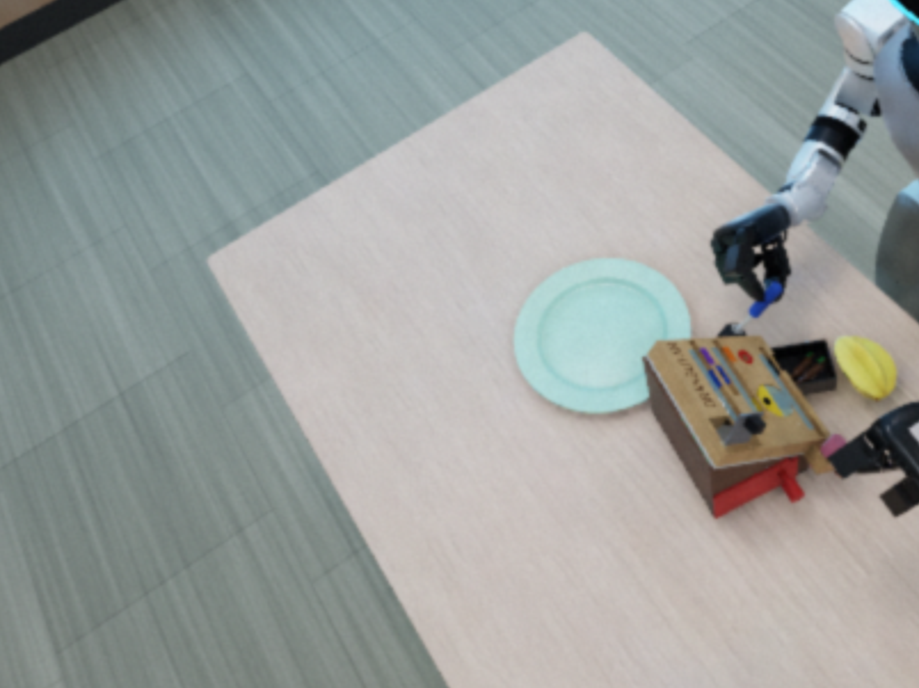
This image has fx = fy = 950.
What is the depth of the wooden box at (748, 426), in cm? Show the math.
Physical size ≈ 22.2 cm
Endpoints: (696, 338), (793, 502)
Size in the image = sqrt((793 - 696)^2 + (502 - 338)^2) = 191 px
Distance = focal length * physical size / size in the image = 950 * 22.2 / 191 = 110.4 cm
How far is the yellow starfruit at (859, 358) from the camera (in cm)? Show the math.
Physical size ≈ 9.3 cm
Endpoints: (838, 338), (891, 390)
Size in the image = sqrt((891 - 838)^2 + (390 - 338)^2) = 74 px
Distance = focal length * physical size / size in the image = 950 * 9.3 / 74 = 119.4 cm
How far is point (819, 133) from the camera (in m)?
1.25
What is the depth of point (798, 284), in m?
1.33
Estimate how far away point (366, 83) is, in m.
2.71
